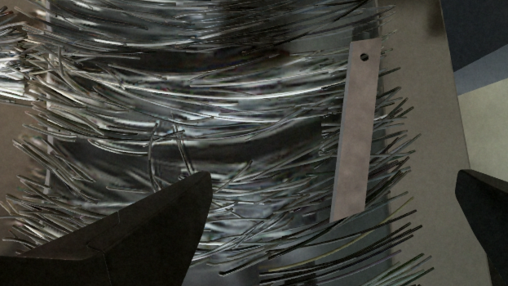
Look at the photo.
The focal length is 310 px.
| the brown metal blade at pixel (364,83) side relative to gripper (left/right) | Right |
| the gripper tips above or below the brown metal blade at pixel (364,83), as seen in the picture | Below |
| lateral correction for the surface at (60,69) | Left by 16 cm |
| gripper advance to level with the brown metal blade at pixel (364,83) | 8 cm |
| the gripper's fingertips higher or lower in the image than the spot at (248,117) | Lower |
